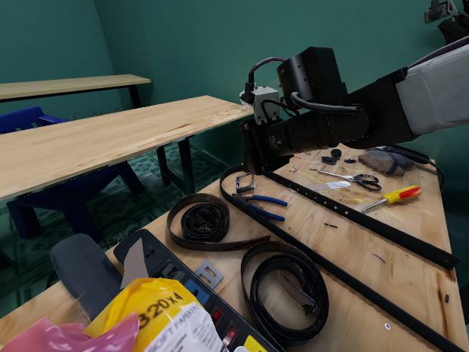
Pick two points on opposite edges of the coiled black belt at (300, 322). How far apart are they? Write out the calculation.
True span ≈ 8.8 cm
Endpoints: (257, 329), (327, 318)
Apparent span = sqrt((327 - 257)^2 + (329 - 318)^2) = 71 px
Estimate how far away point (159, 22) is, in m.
1.422
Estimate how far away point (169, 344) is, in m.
0.133
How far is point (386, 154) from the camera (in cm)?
58.0
